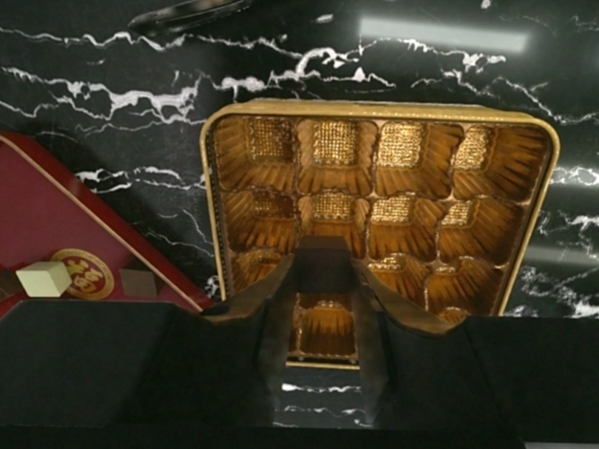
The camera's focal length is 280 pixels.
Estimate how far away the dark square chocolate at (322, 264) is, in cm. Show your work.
True size: about 3.0 cm
Endpoints: (322, 235), (322, 293)
Apparent size = 293 - 235 = 58 px
Depth = focal length * true size / apparent size = 280 * 3.0 / 58 = 14.5 cm
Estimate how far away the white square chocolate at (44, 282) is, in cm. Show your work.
True size: about 2.9 cm
Endpoints: (44, 262), (44, 296)
Apparent size = 296 - 262 = 34 px
Depth = focal length * true size / apparent size = 280 * 2.9 / 34 = 23.9 cm
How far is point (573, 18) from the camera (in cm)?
16.6
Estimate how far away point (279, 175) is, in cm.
17.6
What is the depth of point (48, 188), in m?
0.218
